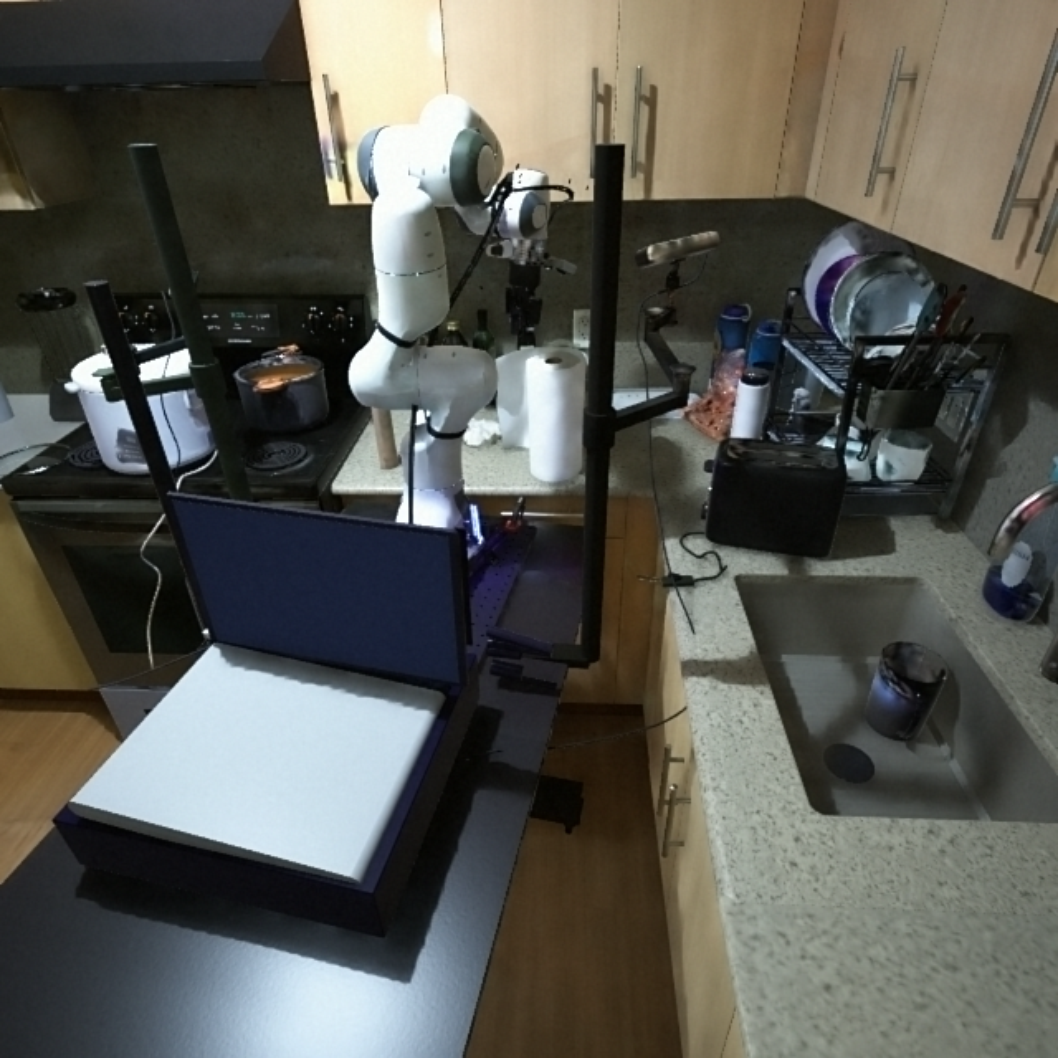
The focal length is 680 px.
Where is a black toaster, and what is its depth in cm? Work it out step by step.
Pixel: (774, 493)
Opposite edges: (709, 489), (842, 504)
Size in the image = √((842 − 709)² + (504 − 489)²) = 134 px
True size ≈ 24.6 cm
Distance = focal length × true size ÷ size in the image = 680 × 24.6 ÷ 134 = 124.8 cm
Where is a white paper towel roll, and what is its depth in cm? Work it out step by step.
Pixel: (533, 374)
Opposite edges: (541, 347), (541, 478)
Size in the image = 478 − 347 = 131 px
True size ≈ 32.1 cm
Distance = focal length × true size ÷ size in the image = 680 × 32.1 ÷ 131 = 166.6 cm
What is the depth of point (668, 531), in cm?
146.0
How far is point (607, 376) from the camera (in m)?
0.867
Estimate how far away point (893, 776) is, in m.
1.189
